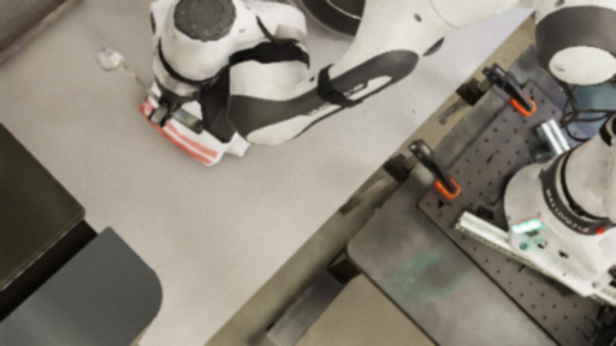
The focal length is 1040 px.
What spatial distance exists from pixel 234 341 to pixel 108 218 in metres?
0.98

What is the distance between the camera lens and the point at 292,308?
2.45 m

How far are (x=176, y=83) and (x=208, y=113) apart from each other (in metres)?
0.06

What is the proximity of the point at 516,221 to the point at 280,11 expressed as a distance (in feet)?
1.86

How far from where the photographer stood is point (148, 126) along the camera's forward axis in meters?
1.61

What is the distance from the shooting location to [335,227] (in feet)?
8.58

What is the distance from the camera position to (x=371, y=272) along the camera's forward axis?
159.0cm

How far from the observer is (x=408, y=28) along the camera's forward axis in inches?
43.88

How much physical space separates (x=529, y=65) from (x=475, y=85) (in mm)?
97

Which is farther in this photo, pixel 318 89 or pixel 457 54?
pixel 457 54

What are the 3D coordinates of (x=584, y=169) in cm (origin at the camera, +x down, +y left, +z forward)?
(-0.4, -37.9, 143.3)

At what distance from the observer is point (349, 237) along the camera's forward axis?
2.62 meters

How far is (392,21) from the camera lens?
1.11 m

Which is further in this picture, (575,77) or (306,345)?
(306,345)

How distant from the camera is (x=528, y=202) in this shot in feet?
5.17

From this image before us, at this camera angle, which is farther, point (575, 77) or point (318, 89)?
point (318, 89)

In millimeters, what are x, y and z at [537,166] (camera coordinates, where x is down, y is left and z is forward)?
(-10, -355, 1615)

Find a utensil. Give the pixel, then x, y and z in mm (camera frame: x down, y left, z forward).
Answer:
(106,61), at (-159, 287, 1486)
